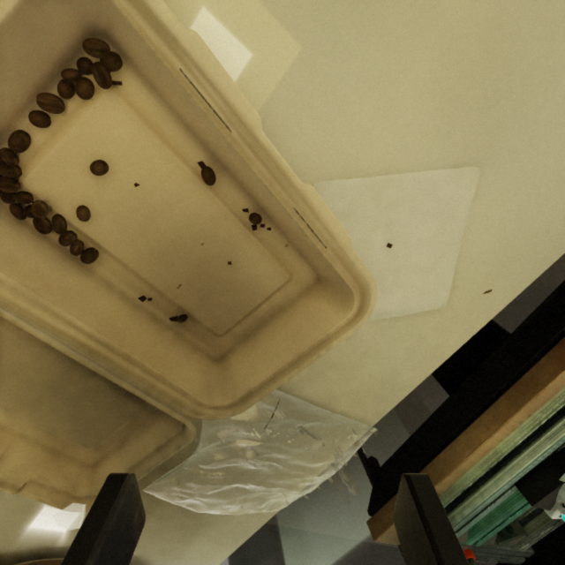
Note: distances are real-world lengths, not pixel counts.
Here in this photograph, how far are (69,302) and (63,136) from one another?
0.304 feet

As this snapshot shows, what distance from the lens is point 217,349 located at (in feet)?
0.875

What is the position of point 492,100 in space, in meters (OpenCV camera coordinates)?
(0.140, -0.122, 0.222)

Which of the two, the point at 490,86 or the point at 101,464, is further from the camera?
the point at 101,464

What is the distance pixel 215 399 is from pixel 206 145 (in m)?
0.176

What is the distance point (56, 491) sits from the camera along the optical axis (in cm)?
26.8

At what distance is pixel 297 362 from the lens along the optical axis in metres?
0.237

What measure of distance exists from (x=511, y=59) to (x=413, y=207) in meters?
0.106

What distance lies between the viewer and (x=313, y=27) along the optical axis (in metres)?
0.182

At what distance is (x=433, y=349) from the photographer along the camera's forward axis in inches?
13.01

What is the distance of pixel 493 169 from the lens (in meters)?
0.247

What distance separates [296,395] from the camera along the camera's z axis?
0.322 metres

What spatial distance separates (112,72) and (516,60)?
24.4 cm

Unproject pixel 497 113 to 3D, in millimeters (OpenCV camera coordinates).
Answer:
(147, -116, 227)

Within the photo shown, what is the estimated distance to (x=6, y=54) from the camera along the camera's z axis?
141mm

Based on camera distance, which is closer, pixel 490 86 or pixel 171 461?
pixel 490 86

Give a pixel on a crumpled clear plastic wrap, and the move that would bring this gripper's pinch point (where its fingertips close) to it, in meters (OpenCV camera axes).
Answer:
(237,472), offset (-0.039, 0.120, 0.205)

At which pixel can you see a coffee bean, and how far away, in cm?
(22,138), 17.4 cm

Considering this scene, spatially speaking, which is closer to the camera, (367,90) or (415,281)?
(367,90)
